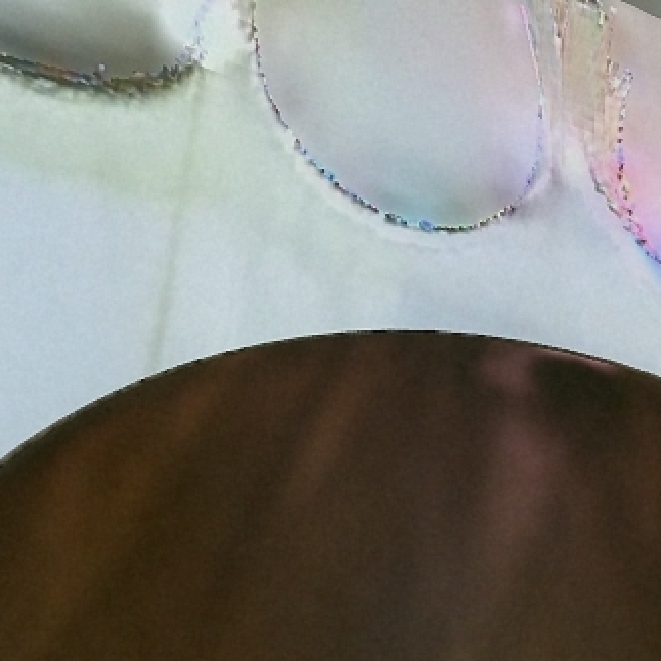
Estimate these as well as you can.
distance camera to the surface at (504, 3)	36 centimeters
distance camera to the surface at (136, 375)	26 centimeters
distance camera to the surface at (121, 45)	28 centimeters
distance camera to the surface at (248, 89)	30 centimeters
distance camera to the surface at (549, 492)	9 centimeters
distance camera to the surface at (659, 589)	9 centimeters
